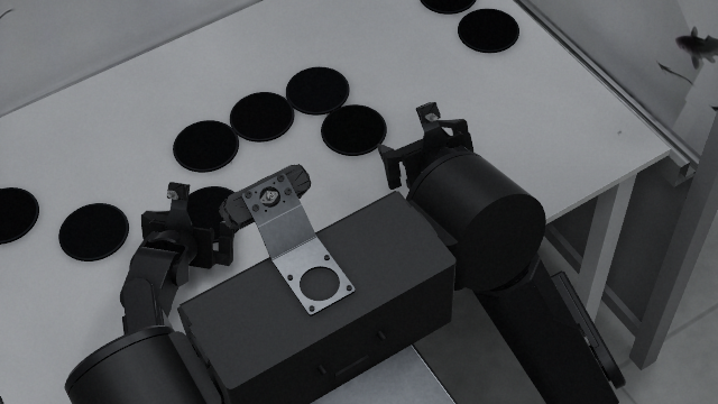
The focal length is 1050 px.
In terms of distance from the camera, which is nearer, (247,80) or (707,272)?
(247,80)

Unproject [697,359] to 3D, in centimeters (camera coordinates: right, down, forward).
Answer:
(75.4, 35.1, 233.9)

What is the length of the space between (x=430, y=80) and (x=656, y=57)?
0.39 metres

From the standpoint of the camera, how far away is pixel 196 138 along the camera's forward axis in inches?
70.83

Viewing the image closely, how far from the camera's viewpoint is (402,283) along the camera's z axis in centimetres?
103.5

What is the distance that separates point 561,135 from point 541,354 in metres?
0.61

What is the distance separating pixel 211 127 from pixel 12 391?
1.812 ft

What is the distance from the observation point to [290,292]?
3.391 ft

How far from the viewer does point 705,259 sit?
249.3 centimetres

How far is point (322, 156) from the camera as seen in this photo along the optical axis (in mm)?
1772

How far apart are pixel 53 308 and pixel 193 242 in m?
0.24

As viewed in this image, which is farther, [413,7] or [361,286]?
[413,7]

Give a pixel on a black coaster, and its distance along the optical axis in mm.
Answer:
(359, 138), 1786 mm

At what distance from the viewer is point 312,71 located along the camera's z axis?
1883 mm

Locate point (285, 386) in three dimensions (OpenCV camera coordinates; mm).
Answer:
(-72, 181, 1030)

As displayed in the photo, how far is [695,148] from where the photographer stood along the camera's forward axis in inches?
71.35

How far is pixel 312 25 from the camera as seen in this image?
1958 mm

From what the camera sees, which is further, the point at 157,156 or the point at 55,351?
the point at 157,156
